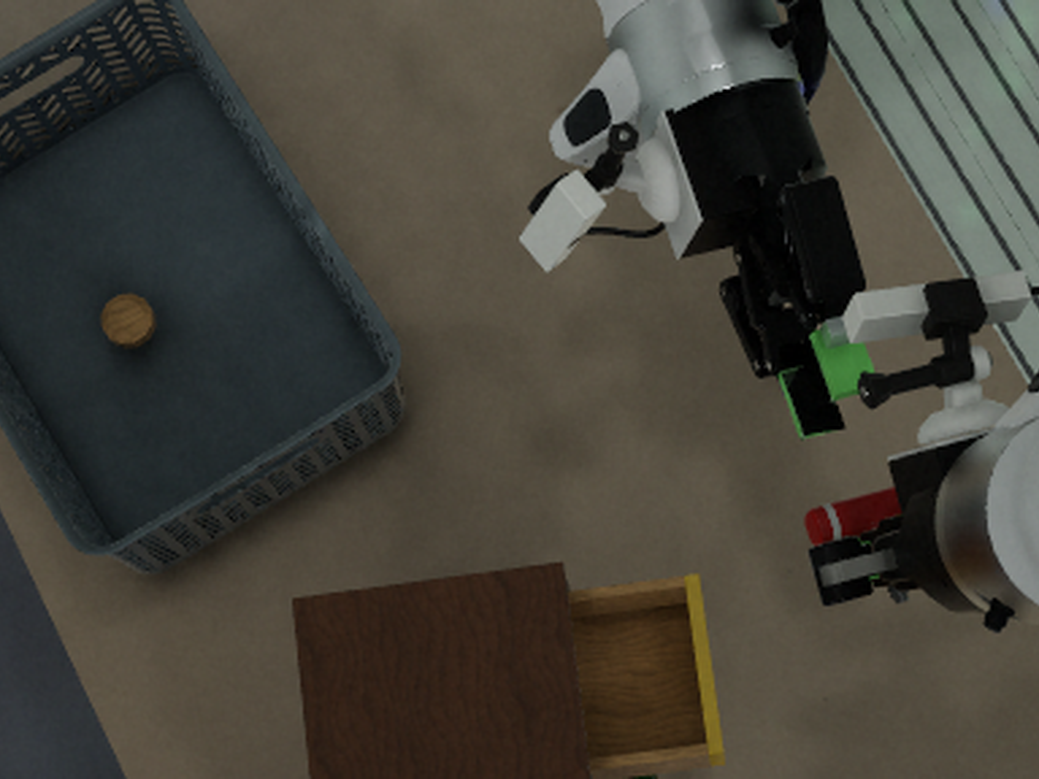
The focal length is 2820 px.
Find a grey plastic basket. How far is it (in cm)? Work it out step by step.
Location: (244, 393)
Edges: (2, 56), (272, 505)
Span in pixels = sqrt((272 - 2)**2 + (505 - 56)**2) = 524 px
Actual span ~ 31.9 cm
Distance = focal length * actual span / span in pixels = 2820 * 31.9 / 524 = 171.7 cm
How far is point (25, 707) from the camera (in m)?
2.658
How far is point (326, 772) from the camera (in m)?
1.476
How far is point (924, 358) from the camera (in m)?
1.748
